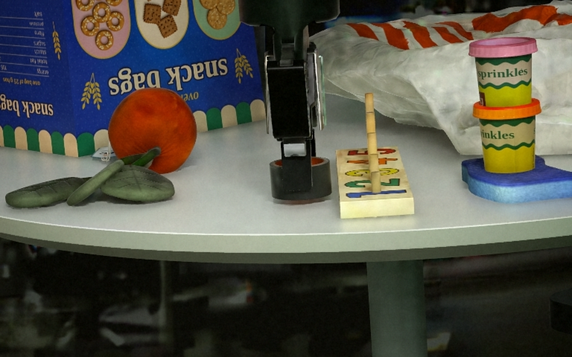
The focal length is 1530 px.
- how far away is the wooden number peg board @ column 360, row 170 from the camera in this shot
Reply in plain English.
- It's roughly 4.0 feet from the lens.
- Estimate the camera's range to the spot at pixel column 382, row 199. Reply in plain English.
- Depth: 3.6 feet.
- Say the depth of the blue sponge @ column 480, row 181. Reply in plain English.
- Roughly 3.7 feet from the viewpoint.
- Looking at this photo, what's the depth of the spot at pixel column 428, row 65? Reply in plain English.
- It's roughly 4.4 feet from the lens.
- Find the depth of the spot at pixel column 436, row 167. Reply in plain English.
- It's 4.2 feet away.
